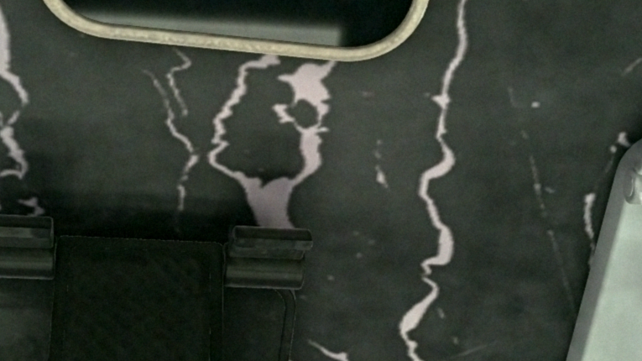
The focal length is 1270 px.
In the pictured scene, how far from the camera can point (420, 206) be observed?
286 millimetres

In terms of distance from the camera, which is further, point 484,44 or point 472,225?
point 472,225

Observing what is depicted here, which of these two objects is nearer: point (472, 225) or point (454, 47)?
point (454, 47)

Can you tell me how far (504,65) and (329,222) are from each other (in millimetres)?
53

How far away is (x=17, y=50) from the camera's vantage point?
0.255 meters

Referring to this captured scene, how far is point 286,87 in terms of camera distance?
0.266m

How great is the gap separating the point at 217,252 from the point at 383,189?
4.0 centimetres

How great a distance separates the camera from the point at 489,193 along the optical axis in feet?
0.938

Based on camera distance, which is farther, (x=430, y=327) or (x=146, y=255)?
(x=430, y=327)

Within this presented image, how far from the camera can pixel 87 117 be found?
0.868 feet

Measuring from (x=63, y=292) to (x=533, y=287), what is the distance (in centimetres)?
11.1

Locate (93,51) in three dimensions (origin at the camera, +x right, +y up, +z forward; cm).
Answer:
(-4.6, 2.6, 25.7)

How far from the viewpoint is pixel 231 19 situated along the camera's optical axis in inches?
9.59

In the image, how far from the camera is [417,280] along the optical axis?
0.973ft

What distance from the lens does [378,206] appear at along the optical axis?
284mm

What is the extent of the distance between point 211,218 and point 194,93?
0.104 feet

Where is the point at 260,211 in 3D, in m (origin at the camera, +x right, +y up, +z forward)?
(-0.013, -0.007, 0.282)

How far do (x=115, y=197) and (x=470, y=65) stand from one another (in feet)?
0.268

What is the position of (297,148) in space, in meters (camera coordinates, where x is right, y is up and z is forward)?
(-0.005, 0.007, 0.274)

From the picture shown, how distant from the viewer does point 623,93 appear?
27.6 centimetres
